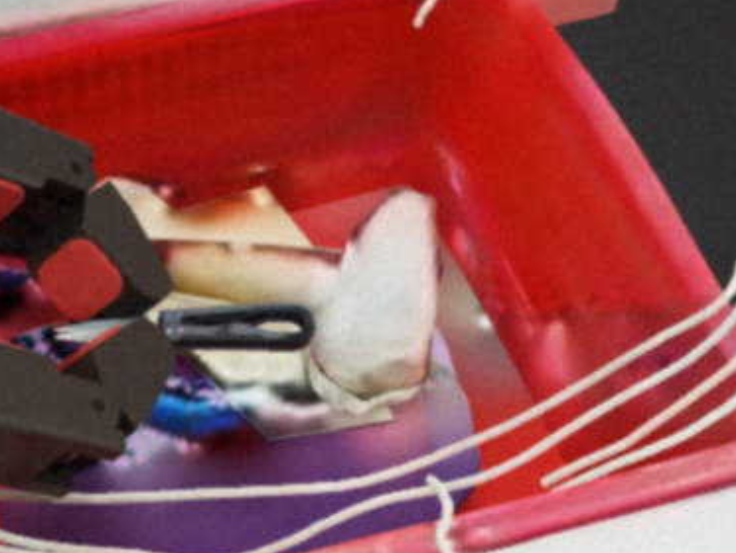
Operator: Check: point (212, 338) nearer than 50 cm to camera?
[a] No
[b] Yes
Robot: [a]
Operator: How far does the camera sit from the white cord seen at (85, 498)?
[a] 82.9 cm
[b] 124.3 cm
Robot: [a]
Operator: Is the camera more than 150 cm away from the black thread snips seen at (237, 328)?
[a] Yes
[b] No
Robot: [b]
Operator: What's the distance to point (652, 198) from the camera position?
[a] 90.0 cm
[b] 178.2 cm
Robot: [a]
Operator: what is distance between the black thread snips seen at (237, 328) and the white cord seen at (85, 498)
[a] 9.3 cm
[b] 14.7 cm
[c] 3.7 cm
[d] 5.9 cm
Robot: [a]
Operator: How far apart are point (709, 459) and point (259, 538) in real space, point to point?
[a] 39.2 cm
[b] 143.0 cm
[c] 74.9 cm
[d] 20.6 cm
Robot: [d]
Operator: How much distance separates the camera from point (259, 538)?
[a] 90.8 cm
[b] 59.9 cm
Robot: [a]
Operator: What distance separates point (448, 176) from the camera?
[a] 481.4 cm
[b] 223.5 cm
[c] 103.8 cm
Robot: [c]
